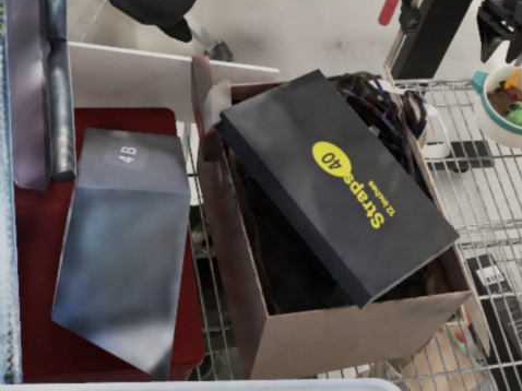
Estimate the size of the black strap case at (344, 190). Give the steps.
Actual span ~ 26.5 cm
Edges: (265, 91), (411, 274)
Apparent span = sqrt((411 - 265)**2 + (274 - 91)**2) = 234 px
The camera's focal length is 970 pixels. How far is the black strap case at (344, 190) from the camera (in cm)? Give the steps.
Depth = focal length * actual span / apparent span = 970 * 26.5 / 234 = 109.9 cm
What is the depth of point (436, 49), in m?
1.93
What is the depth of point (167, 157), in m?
1.04
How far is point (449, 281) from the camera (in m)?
1.16
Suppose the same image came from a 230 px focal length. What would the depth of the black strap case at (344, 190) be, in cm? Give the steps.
Depth = focal length * actual span / apparent span = 230 * 26.5 / 234 = 26.0 cm
